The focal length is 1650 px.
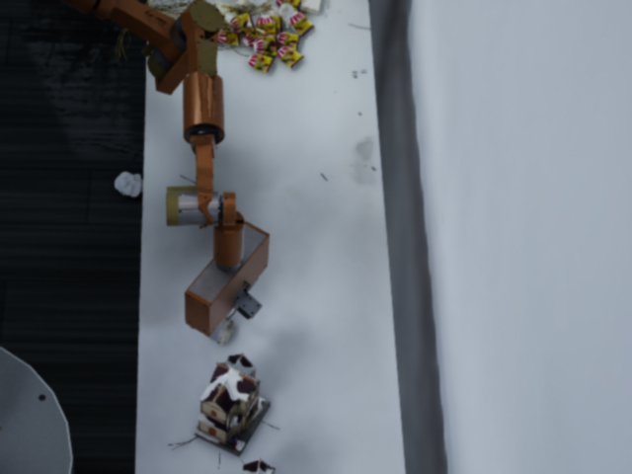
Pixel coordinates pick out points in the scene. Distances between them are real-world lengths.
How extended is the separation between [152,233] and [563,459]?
108.0 cm

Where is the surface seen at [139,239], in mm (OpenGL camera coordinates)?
(-380, -5, -3566)

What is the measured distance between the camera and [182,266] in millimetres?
2631

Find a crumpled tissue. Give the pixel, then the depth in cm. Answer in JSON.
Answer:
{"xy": [123, 182], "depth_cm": 361.6}

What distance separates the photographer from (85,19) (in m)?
3.927

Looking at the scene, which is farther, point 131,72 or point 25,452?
point 131,72

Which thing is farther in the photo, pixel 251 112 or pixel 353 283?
pixel 251 112

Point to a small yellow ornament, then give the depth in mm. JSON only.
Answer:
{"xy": [264, 45], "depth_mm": 2888}

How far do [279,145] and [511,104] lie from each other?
78.2 centimetres

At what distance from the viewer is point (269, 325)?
2.577 metres

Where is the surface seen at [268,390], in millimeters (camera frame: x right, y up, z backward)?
(-73, -233, -2508)

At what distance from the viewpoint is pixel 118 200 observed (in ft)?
11.883

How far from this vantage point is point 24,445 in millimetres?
2867

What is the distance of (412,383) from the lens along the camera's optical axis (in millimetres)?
2978

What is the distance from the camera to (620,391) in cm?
151.9

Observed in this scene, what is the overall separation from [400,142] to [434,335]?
1.921 feet

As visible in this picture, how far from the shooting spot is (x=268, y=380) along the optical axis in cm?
251.9

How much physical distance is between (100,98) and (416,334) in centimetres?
119.4

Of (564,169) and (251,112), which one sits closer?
(564,169)
